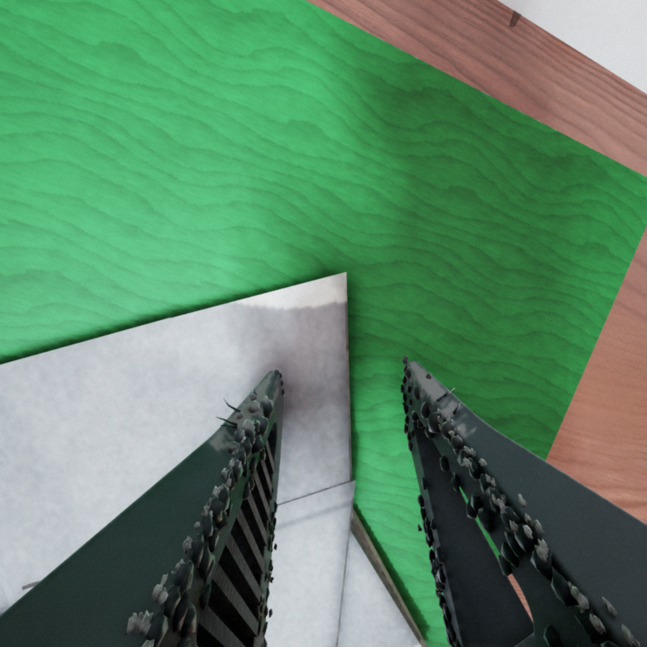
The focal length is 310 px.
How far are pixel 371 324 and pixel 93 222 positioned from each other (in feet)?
0.342

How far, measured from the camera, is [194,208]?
110mm

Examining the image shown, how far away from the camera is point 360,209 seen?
0.117 m

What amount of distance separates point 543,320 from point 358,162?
9.9cm

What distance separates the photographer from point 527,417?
5.34 inches

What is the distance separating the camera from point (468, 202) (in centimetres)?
12.2

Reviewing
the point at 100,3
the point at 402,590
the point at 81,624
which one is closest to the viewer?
the point at 81,624

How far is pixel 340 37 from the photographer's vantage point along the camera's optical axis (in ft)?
0.358

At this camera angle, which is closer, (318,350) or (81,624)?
(81,624)

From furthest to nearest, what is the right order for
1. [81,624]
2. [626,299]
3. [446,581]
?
[626,299] > [446,581] > [81,624]

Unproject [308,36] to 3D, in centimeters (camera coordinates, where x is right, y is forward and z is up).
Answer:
(-0.5, 10.8, 9.9)

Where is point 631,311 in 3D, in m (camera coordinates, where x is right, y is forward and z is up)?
(0.254, 0.259, 0.010)

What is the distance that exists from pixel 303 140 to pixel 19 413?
13.2 centimetres

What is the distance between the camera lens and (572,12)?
20.7 centimetres

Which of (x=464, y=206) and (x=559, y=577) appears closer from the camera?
(x=559, y=577)

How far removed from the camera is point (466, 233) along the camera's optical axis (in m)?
0.123

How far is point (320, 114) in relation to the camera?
0.365ft

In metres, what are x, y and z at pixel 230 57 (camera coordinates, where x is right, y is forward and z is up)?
(-0.031, 0.106, 0.090)

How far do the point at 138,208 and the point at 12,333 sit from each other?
61 millimetres

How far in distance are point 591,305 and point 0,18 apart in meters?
0.233

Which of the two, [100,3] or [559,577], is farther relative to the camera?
[100,3]

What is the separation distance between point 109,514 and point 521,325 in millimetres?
169

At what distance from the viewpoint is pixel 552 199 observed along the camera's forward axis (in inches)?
4.94
